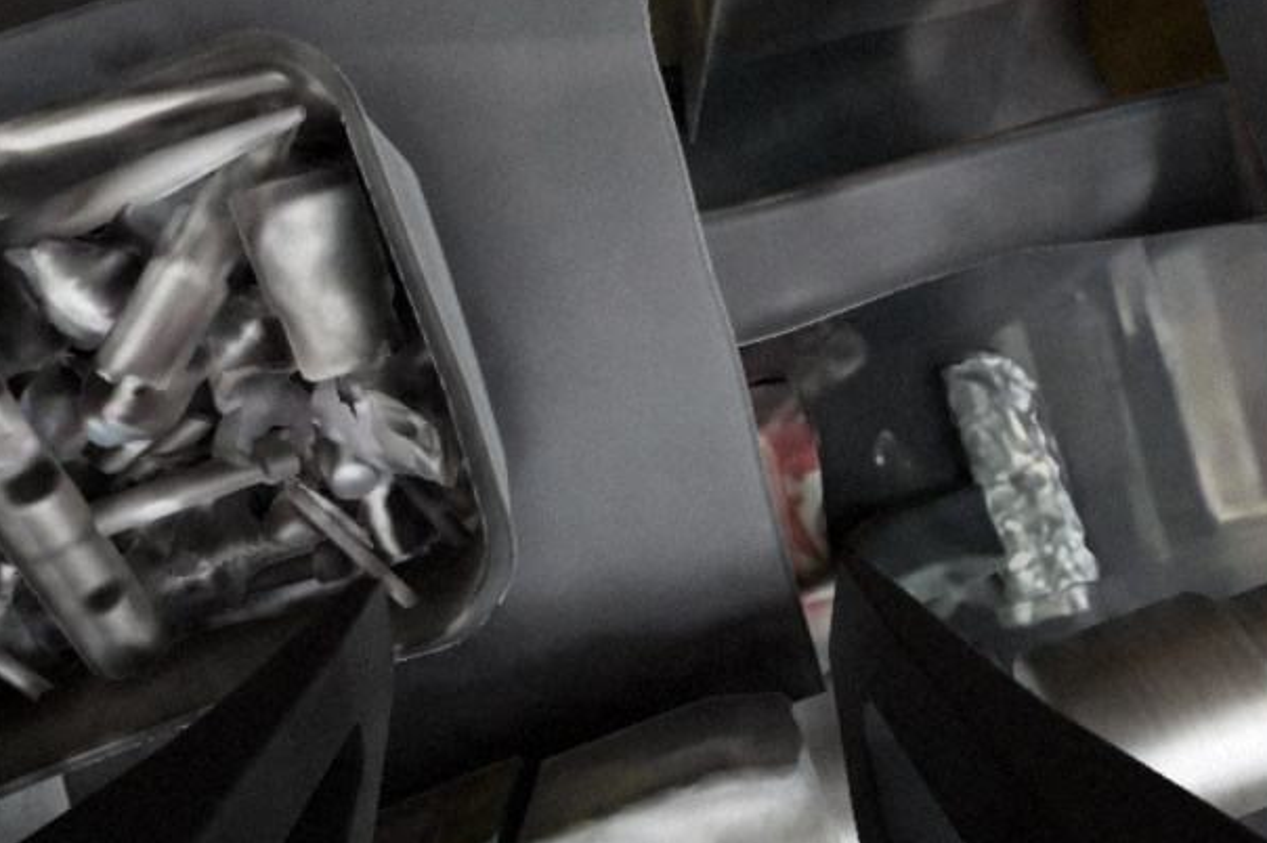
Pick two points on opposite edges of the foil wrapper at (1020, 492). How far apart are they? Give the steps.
True size ≈ 17.0 cm
Edges: (971, 356), (1057, 592)
Size in the image = √((1057 − 971)² + (592 − 356)²) = 251 px
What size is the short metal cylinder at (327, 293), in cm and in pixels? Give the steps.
True size ≈ 3.7 cm
Edges: (287, 174), (353, 371)
Size in the image = √((353 − 287)² + (371 − 174)²) = 208 px
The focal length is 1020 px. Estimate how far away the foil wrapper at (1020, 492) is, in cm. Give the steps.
Depth = focal length × true size / size in the image = 1020 × 17.0 / 251 = 69.1 cm
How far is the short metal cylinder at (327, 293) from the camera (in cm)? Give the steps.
Depth = focal length × true size / size in the image = 1020 × 3.7 / 208 = 18.1 cm
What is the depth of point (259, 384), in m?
0.203
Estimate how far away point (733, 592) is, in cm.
22.2
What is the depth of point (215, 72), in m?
0.179
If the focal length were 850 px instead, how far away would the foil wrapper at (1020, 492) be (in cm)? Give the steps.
Depth = focal length × true size / size in the image = 850 × 17.0 / 251 = 57.6 cm
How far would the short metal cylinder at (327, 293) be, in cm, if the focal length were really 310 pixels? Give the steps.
Depth = focal length × true size / size in the image = 310 × 3.7 / 208 = 5.5 cm
